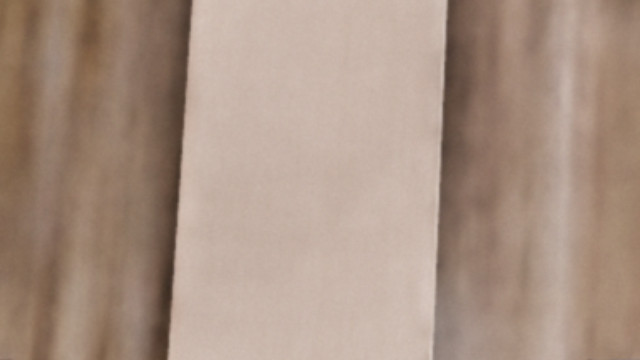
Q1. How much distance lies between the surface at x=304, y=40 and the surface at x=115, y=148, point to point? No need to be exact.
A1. 3cm

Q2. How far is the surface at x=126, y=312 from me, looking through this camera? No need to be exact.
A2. 14cm

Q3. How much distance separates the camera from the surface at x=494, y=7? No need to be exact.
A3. 15cm

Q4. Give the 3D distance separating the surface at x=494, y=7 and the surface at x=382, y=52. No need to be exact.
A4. 2cm

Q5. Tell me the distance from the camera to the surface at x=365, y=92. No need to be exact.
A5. 13cm

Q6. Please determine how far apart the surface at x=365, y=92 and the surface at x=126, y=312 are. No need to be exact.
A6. 4cm

